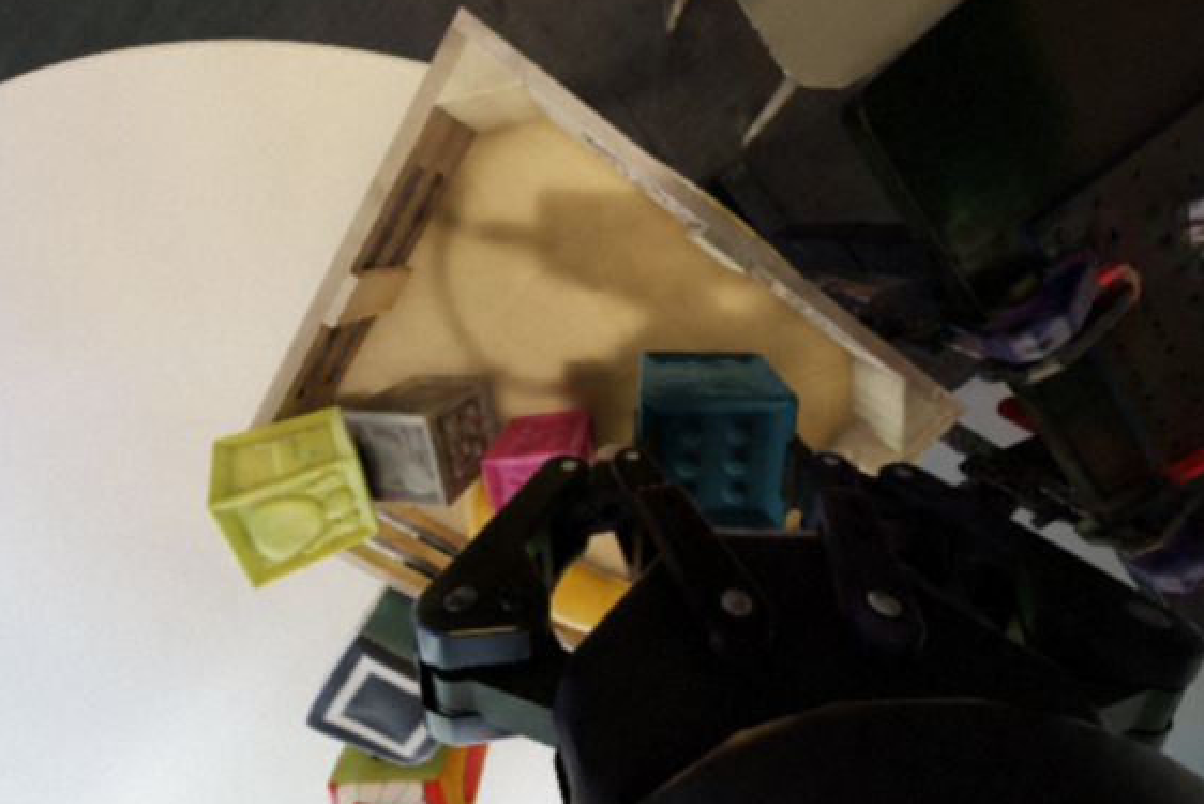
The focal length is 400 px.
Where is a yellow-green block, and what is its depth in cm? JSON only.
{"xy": [296, 496], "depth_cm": 18.5}
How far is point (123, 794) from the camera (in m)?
0.37
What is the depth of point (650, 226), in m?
0.23
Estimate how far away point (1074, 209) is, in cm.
25.3
